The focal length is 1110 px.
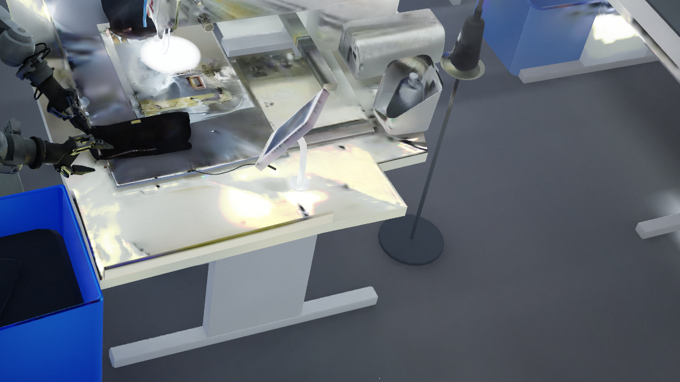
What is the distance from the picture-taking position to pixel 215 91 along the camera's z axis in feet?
10.427

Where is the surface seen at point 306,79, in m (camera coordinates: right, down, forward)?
(-0.099, -0.329, 3.278)

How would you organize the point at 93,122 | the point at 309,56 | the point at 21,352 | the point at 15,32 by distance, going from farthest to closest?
the point at 309,56, the point at 93,122, the point at 15,32, the point at 21,352

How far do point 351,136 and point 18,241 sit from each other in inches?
37.53

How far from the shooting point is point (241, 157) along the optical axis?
301.4 cm

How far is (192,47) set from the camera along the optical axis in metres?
3.300

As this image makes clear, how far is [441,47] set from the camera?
3.408m

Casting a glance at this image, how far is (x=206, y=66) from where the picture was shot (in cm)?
324.8

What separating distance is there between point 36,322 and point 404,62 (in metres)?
1.300

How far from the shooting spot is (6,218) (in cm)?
289.1

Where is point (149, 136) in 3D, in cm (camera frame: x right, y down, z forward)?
(-51.5, -14.8, 298.9)

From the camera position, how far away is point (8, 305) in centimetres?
273.9

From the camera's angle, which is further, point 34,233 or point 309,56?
point 309,56

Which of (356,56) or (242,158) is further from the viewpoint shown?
(356,56)

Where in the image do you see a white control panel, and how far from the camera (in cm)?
(299, 123), 279.0 cm

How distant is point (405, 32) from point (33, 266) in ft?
4.240

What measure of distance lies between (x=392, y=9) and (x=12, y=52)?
1152 millimetres

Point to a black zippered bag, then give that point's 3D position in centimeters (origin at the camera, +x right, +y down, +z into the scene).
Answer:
[163,138], at (-47.7, -14.1, 299.8)

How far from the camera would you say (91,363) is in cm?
281.7
